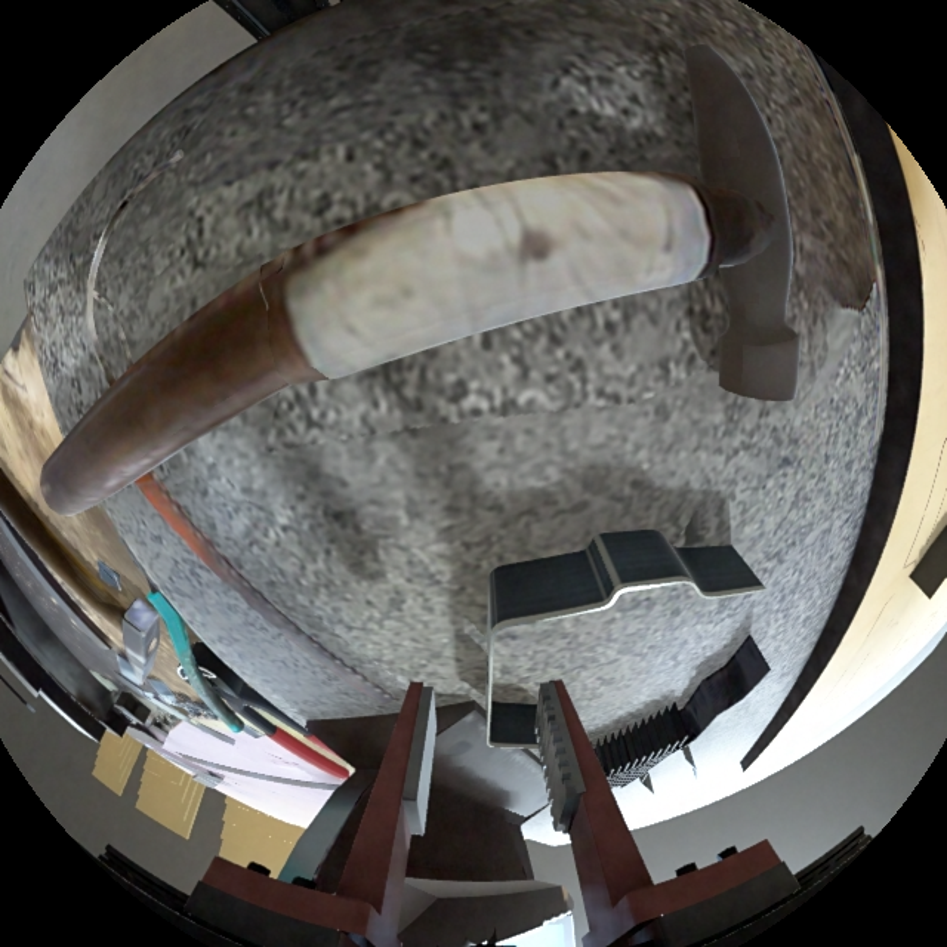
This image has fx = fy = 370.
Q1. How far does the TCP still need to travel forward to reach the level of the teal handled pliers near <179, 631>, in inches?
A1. 2 in

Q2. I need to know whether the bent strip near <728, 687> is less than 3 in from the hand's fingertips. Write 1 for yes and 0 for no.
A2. 0

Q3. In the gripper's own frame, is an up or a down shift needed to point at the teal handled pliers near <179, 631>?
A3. down

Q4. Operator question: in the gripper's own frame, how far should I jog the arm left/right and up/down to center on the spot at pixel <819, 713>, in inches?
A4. 13 in to the right, then 7 in down

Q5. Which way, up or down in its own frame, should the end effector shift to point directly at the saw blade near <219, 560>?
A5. up

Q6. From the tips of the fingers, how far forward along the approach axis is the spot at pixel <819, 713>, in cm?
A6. 8 cm

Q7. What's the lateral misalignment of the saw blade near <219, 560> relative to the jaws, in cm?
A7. 10 cm to the left

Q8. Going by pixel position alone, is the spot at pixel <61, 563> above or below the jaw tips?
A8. above

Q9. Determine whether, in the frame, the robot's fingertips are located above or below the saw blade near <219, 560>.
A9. below

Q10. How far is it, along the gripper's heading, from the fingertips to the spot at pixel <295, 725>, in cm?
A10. 10 cm

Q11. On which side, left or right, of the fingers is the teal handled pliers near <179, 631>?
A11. left

